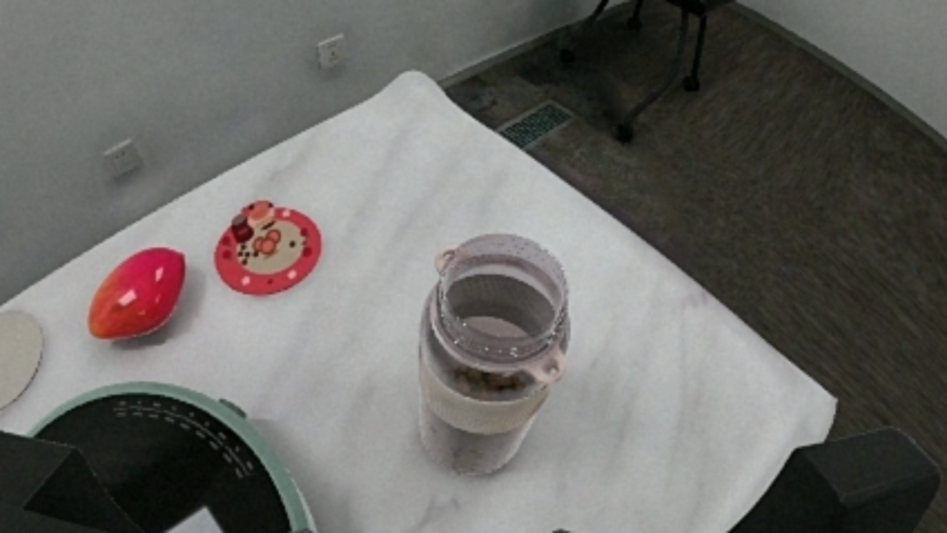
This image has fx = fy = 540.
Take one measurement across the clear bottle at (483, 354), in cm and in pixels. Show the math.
Physical size: about 7.6 cm
Opposite edges: (418, 354), (565, 354)
Size in pixels = 565 - 418 = 147 px
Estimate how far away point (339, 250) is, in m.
0.525
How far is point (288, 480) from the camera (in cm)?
32.2
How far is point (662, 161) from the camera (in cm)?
168.6
